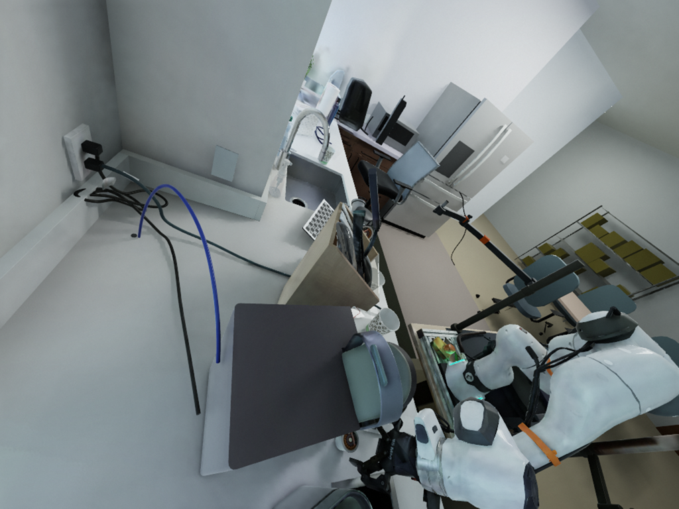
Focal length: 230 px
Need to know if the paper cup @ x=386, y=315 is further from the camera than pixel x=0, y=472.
Yep
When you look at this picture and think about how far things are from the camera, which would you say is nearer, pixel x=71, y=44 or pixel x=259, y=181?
Pixel x=71, y=44
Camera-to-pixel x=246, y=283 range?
76.1 cm
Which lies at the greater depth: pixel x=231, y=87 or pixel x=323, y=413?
Pixel x=231, y=87
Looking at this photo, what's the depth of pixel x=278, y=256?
89.9 cm
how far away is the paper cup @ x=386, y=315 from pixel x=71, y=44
103.3 cm
